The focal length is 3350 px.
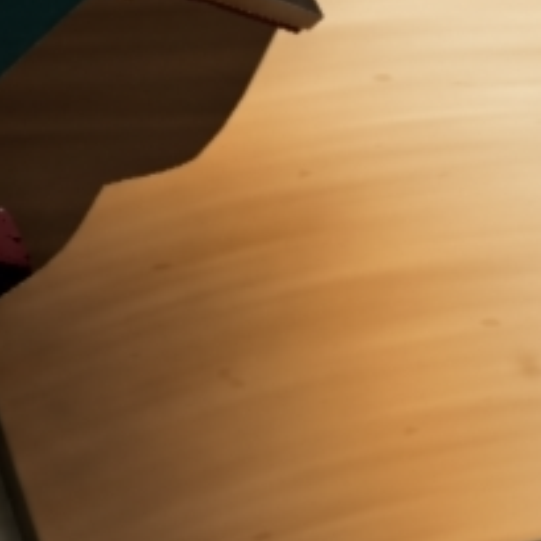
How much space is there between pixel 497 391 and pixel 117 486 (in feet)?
0.29

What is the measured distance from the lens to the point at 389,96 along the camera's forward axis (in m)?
0.79

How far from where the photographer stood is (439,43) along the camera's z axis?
0.80 metres

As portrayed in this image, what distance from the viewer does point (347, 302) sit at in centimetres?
75.4

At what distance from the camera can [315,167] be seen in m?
0.78

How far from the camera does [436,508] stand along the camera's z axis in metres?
0.72

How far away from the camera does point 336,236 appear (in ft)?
2.51

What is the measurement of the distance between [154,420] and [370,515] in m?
0.05

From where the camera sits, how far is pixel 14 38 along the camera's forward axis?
2.168 ft

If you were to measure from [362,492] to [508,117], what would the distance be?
0.375ft

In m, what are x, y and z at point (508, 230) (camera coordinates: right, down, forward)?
(0.055, -0.009, 0.771)

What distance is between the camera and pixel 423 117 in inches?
31.07

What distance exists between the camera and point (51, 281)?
2.456 feet

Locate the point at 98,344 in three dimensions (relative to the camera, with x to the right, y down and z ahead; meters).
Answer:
(-0.038, 0.016, 0.740)

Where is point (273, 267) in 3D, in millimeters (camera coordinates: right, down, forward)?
(1, -1, 757)
